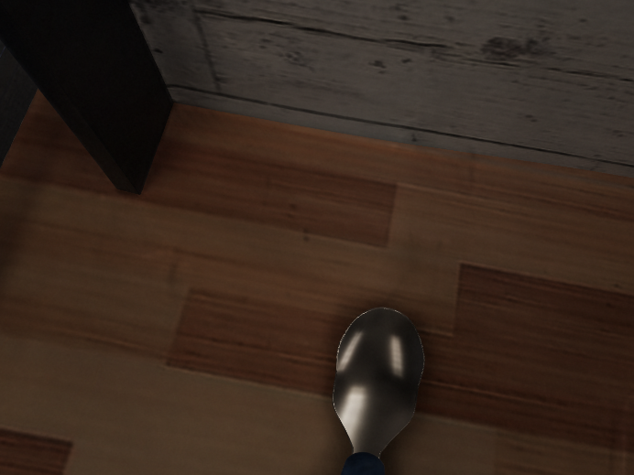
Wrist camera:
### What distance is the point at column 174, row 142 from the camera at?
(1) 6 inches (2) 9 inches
2

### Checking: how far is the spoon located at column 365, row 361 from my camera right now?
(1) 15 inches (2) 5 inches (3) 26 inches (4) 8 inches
4

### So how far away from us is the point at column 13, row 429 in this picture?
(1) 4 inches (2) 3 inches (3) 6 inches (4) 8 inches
4

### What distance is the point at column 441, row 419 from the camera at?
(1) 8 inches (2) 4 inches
1

